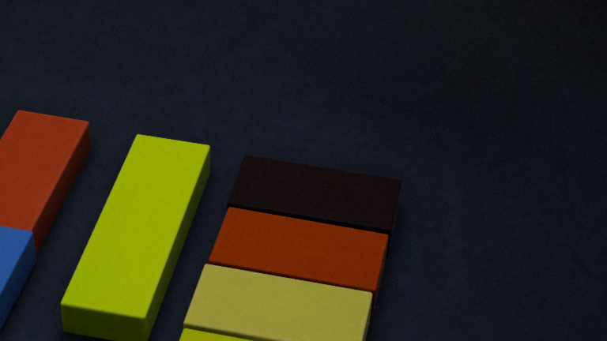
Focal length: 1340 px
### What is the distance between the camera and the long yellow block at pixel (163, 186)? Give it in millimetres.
478

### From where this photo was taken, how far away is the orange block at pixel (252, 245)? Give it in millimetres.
457

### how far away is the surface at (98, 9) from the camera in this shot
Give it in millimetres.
587

